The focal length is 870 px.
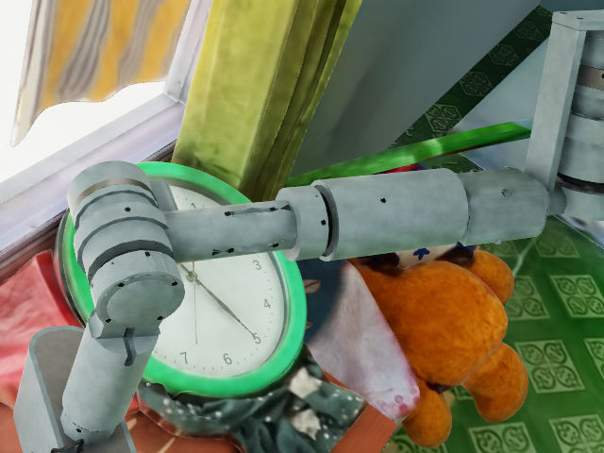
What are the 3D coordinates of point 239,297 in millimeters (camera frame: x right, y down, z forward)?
(-67, 76, 938)

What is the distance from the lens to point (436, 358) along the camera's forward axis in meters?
1.35

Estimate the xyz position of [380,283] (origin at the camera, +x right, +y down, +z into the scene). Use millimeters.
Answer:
(125, 91, 1385)

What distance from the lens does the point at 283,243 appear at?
0.55 meters

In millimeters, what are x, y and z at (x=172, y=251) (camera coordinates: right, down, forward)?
(-75, 14, 506)

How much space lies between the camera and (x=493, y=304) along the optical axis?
1.41 metres

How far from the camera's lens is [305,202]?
54.2 centimetres

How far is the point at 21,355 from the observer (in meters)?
0.76

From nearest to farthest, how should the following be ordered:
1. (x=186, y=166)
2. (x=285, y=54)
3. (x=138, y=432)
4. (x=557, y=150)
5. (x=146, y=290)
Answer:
(x=146, y=290)
(x=557, y=150)
(x=138, y=432)
(x=285, y=54)
(x=186, y=166)

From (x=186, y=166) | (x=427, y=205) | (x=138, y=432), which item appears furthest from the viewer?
(x=186, y=166)

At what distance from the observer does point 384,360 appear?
4.266 feet

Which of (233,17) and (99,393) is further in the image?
(233,17)

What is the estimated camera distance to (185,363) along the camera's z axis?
0.85m

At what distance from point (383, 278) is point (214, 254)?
0.88 m

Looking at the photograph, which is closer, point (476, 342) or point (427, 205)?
point (427, 205)

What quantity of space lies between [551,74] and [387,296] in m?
0.81

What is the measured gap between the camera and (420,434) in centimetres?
133.3

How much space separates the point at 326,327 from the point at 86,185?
732 mm

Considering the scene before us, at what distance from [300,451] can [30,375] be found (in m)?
0.33

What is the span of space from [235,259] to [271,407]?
18.4cm

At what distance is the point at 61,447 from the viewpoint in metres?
0.56

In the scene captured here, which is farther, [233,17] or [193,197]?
[193,197]

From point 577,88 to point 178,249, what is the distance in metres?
0.29
